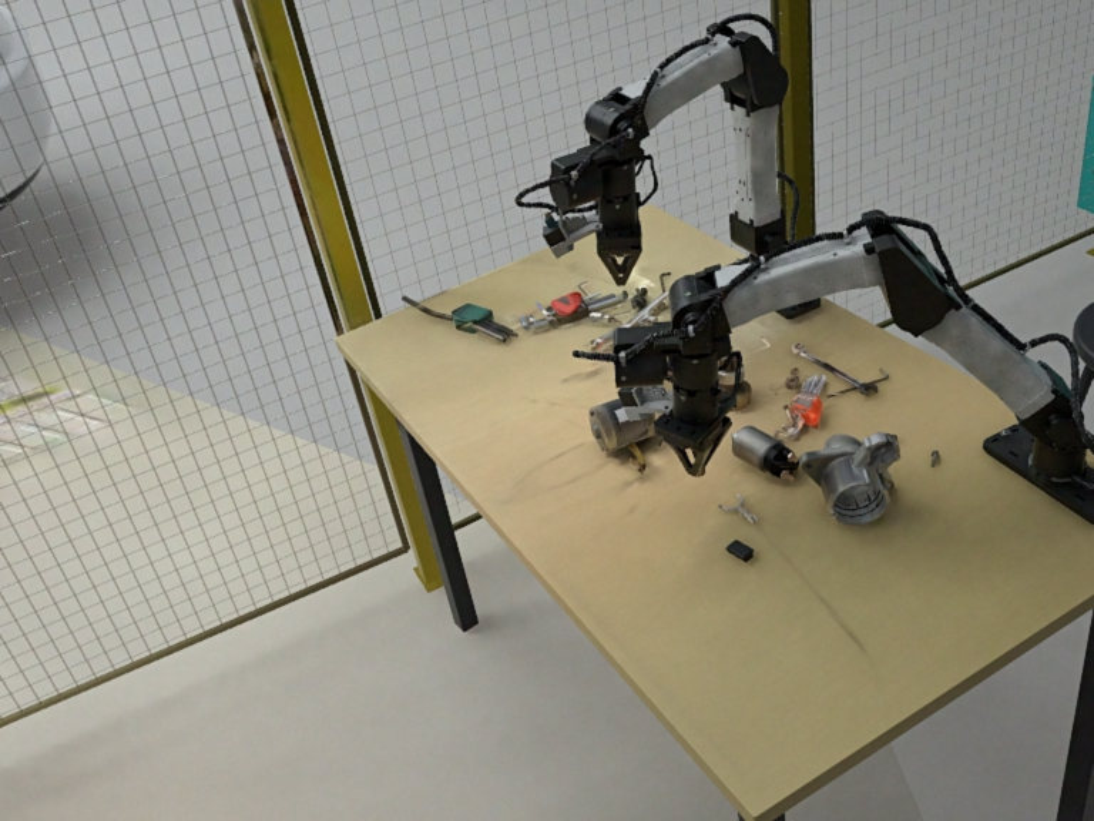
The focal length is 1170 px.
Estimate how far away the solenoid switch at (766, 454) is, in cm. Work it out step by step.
Real size ≈ 10.9 cm
Edge pixels: (730, 434), (796, 470)
Apparent size = √((796 − 730)² + (470 − 434)²) = 75 px
Distance = focal length × real size ÷ apparent size = 1170 × 10.9 ÷ 75 = 170.0 cm
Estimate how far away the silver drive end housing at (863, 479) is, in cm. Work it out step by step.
Real size ≈ 12.0 cm
Edge pixels: (837, 434), (883, 511)
Apparent size = √((883 − 837)² + (511 − 434)²) = 90 px
Distance = focal length × real size ÷ apparent size = 1170 × 12.0 ÷ 90 = 156.0 cm
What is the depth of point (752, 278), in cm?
134.2
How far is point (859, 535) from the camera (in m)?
1.500
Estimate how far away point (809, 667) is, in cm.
134.3
